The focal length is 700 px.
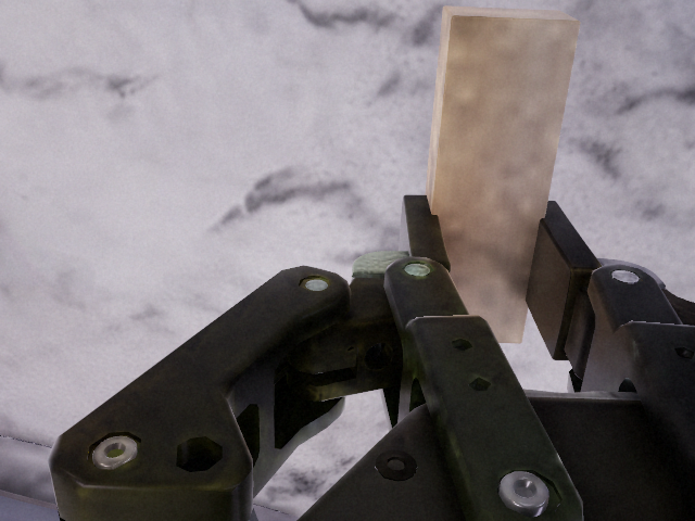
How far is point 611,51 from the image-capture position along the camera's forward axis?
23.6 centimetres

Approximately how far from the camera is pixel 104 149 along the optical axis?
0.251 metres

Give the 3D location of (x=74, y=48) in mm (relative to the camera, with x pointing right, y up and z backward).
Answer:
(-91, 71, -234)

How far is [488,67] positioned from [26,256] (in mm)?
205

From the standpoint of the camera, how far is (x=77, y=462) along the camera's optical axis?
8.0 cm

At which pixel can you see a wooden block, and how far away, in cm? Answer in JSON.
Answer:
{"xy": [493, 124], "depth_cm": 14.5}

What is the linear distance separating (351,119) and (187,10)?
0.213ft

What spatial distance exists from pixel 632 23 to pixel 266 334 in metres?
0.188

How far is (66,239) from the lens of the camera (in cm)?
26.9

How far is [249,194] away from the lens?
26.0cm

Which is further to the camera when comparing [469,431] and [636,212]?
[636,212]

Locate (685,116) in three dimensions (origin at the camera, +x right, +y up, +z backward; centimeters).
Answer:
(11.9, 5.1, -24.7)

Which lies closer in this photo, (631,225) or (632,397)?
(632,397)

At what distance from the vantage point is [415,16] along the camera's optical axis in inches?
9.05

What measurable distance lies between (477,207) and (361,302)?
0.141ft

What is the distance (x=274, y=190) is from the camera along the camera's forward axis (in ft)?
0.851

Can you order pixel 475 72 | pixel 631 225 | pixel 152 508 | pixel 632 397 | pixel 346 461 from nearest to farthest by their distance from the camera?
pixel 152 508, pixel 632 397, pixel 475 72, pixel 631 225, pixel 346 461

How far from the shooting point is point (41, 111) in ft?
0.802
